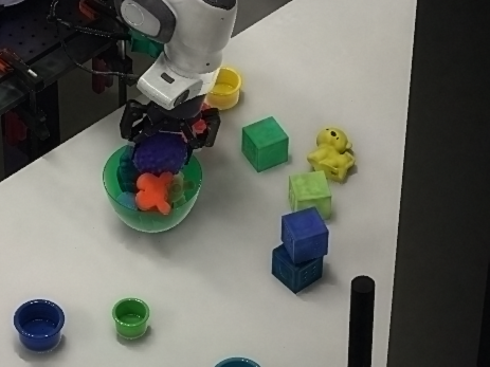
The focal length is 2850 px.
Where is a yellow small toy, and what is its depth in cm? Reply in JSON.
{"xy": [337, 144], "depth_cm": 440.3}
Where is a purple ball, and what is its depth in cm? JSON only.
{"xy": [162, 151], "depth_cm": 423.9}
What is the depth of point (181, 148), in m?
4.25
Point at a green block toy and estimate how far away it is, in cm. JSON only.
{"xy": [256, 146], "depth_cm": 437.4}
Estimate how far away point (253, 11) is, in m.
5.21
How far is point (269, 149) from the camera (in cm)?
438.4
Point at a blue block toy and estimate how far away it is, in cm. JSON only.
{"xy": [303, 243], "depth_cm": 417.6}
